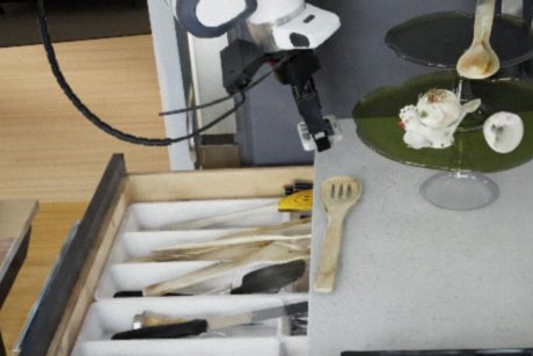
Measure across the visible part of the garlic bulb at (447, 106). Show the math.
True size ≈ 4.6 cm
Edge pixels: (442, 127), (451, 92)
Size in the image = √((451 - 442)² + (127 - 92)²) = 36 px
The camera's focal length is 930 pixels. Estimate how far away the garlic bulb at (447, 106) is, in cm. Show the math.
Depth = focal length · true size / size in the image = 930 · 4.6 / 36 = 118.8 cm
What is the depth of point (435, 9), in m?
1.478
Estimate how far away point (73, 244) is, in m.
1.368
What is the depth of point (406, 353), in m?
0.958
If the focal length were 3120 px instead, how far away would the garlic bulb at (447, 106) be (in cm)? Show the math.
Depth = focal length · true size / size in the image = 3120 · 4.6 / 36 = 398.7 cm
